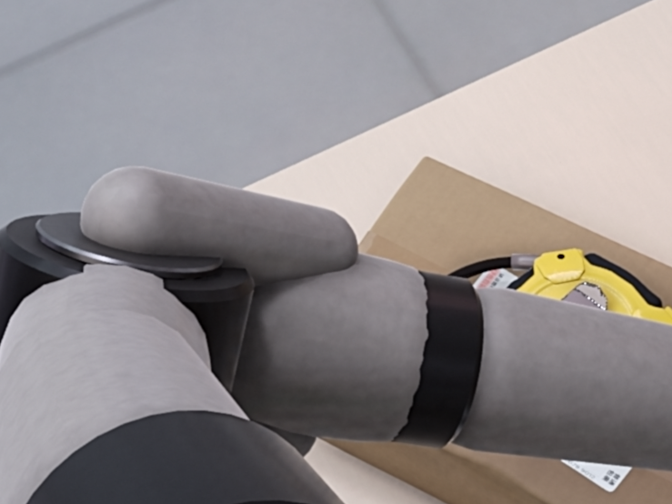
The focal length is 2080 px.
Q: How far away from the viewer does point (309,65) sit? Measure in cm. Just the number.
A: 220.4
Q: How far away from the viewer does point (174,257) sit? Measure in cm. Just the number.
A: 69.1
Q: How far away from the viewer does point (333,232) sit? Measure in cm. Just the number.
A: 73.7
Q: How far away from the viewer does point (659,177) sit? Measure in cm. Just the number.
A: 120.2
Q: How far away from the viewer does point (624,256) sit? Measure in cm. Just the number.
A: 109.7
